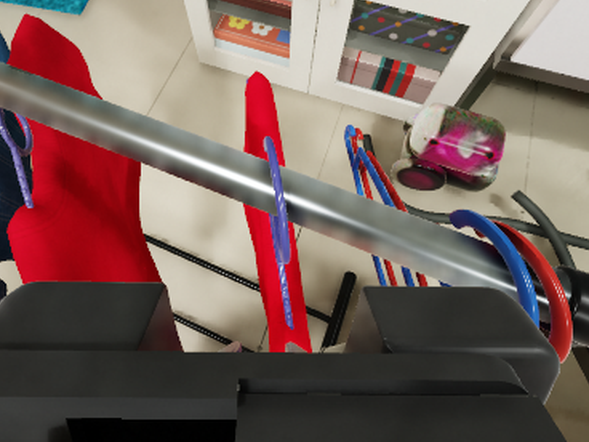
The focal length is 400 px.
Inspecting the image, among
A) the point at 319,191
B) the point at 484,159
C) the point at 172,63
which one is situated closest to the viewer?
the point at 319,191

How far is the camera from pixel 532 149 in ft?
4.22

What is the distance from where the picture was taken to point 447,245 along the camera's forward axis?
175mm

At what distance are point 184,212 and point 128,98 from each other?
46.0 cm

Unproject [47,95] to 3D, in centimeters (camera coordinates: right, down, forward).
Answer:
(-12.3, -6.3, 18.7)

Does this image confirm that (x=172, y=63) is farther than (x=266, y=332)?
Yes

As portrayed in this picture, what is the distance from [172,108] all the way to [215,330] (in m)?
0.71

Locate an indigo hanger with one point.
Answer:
[284,244]

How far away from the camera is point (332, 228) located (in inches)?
7.10

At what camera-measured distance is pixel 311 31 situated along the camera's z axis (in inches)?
40.04

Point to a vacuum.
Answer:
(434,132)

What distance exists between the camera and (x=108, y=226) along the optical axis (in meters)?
0.39

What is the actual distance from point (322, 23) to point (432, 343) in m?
1.07

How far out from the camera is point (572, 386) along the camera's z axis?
1091 millimetres

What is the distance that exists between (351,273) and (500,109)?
0.76m

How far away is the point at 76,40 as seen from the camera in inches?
52.72

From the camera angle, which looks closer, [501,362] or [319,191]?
[501,362]

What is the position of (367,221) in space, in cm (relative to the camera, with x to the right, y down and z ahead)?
(3.1, -0.1, 17.6)

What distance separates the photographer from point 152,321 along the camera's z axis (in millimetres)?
48
